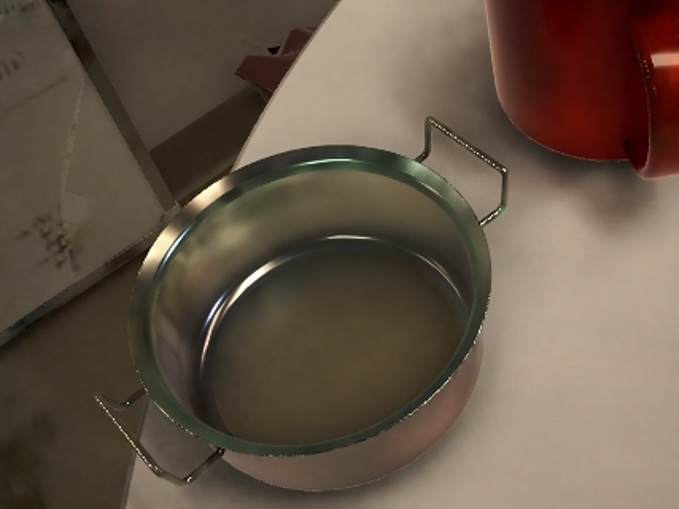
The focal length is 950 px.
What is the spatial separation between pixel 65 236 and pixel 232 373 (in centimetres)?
98.8

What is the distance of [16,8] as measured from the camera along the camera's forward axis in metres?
1.02

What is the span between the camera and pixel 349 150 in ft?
0.93

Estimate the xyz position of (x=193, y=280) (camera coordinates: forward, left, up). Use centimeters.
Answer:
(29.0, 4.4, -0.8)

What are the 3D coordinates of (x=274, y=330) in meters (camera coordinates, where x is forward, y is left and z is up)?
(0.296, 0.020, -0.023)

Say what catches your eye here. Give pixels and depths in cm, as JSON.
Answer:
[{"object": "round metal container", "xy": [279, 274], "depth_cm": 30.8}]

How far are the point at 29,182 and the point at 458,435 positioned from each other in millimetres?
984

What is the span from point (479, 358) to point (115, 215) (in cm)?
104.5

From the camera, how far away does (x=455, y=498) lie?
0.830 ft

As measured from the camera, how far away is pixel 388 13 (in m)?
0.38

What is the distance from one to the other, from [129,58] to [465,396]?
100.5cm

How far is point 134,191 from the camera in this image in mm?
1247

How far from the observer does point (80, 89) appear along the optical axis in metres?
1.12

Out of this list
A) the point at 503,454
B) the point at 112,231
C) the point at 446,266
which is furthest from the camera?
the point at 112,231

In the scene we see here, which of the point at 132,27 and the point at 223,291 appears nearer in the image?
the point at 223,291

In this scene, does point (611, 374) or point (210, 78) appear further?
point (210, 78)

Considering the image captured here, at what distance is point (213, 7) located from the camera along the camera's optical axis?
120.7 cm

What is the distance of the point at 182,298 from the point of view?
28.6cm
